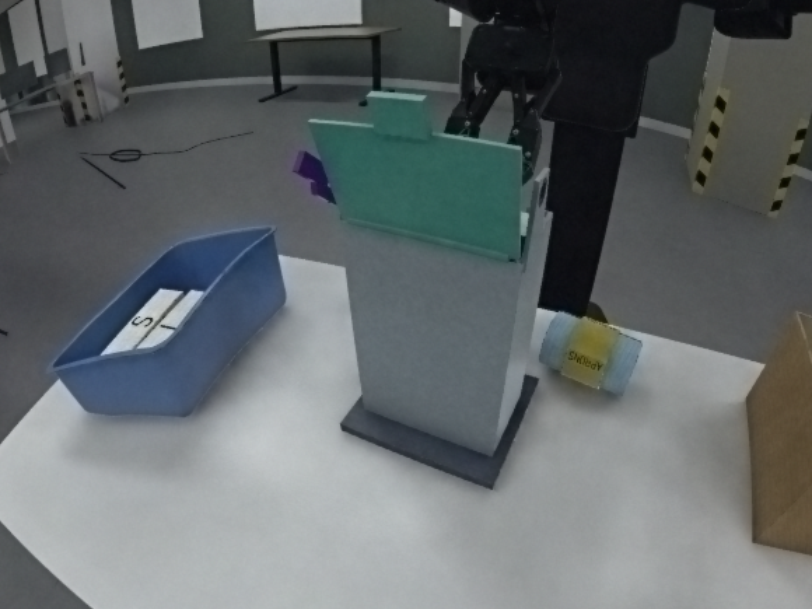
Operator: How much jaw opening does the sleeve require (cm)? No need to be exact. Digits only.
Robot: 5
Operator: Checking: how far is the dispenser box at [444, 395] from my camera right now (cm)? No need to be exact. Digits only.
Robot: 45
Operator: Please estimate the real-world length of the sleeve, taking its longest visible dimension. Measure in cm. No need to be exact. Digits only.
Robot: 7
